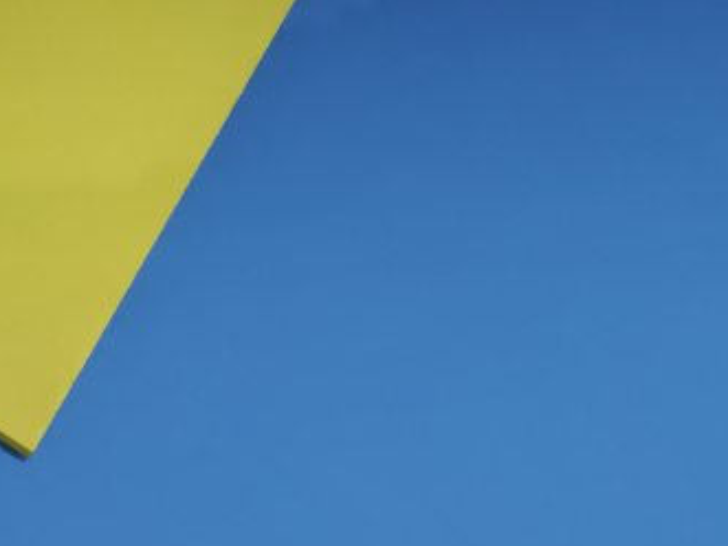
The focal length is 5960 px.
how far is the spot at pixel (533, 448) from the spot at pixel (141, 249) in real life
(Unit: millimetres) Approximately 42 mm.
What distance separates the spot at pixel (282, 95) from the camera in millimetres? Approximately 567 mm.
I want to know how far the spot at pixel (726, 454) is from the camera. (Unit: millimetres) Approximately 564 mm.
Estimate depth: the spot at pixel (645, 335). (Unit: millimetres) Approximately 571 mm.
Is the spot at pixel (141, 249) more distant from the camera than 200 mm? Yes.
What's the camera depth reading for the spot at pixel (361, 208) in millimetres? Approximately 561 mm.
